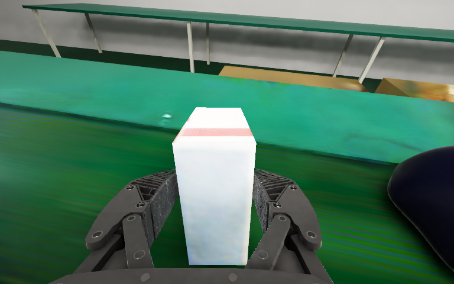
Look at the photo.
Could a parallel gripper set to 10 cm close around the white box @ [210, 138]? -> yes
What is the maximum extent of the white box @ [210, 138] (cm)? -> 17.1 cm
